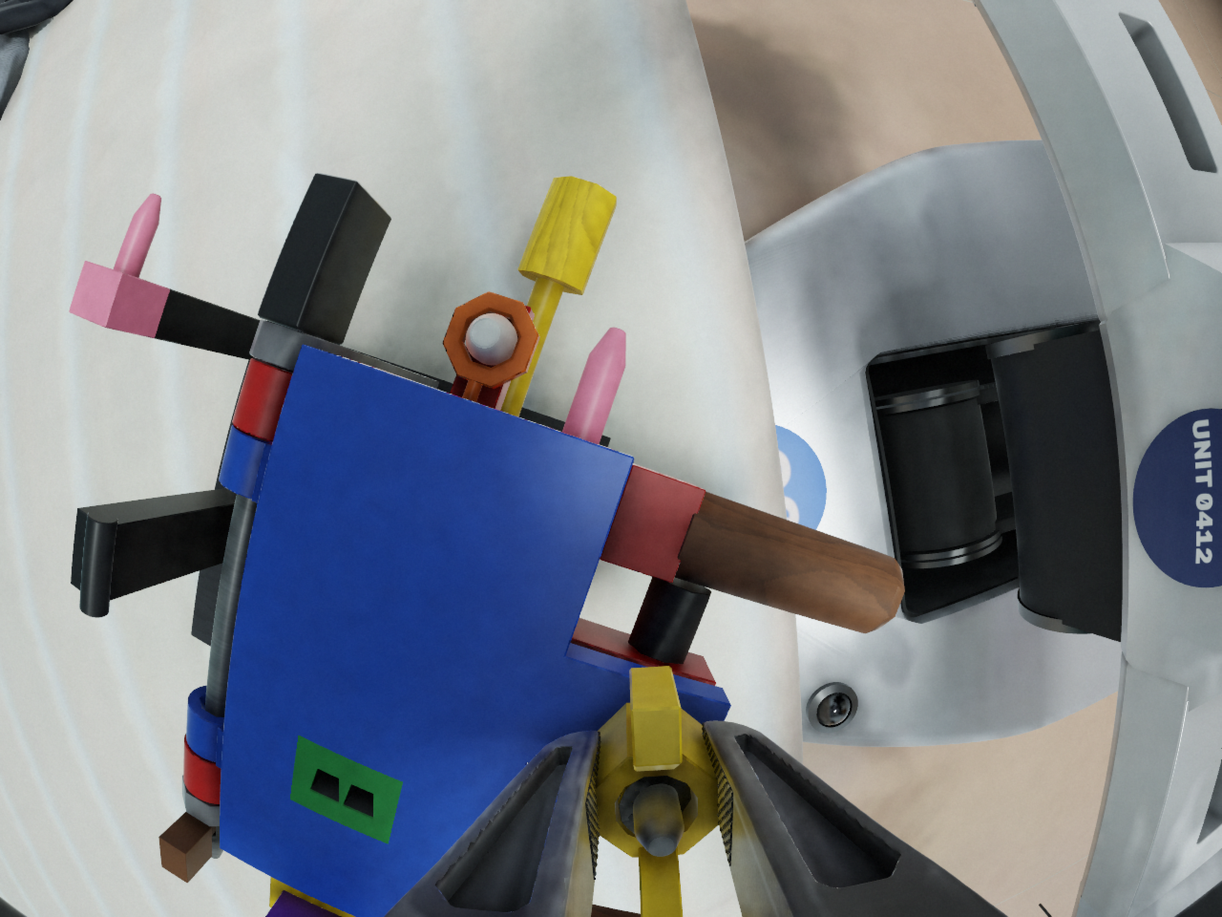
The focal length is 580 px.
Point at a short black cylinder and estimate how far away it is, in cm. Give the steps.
Position in the image: (687, 602)
Edges: (640, 608), (696, 629)
Apparent size = √((696 − 640)² + (629 − 608)²) = 60 px
Actual size ≈ 1.3 cm
Depth = focal length × actual size ÷ apparent size = 580 × 1.3 ÷ 60 = 12.6 cm
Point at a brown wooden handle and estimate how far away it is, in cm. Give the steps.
Position in the image: (663, 536)
Edges: (744, 598), (773, 515)
Apparent size = √((773 − 744)² + (598 − 515)²) = 88 px
Actual size ≈ 1.9 cm
Depth = focal length × actual size ÷ apparent size = 580 × 1.9 ÷ 88 = 12.5 cm
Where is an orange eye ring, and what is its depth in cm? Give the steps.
Position in the image: (474, 309)
Edges: (450, 362), (532, 321)
Apparent size = √((532 − 450)² + (362 − 321)²) = 92 px
Actual size ≈ 1.8 cm
Depth = focal length × actual size ÷ apparent size = 580 × 1.8 ÷ 92 = 11.3 cm
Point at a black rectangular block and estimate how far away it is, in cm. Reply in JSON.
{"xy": [326, 235], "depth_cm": 10.0}
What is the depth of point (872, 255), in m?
0.394
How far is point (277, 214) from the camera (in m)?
0.209
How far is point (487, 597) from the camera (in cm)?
9.7
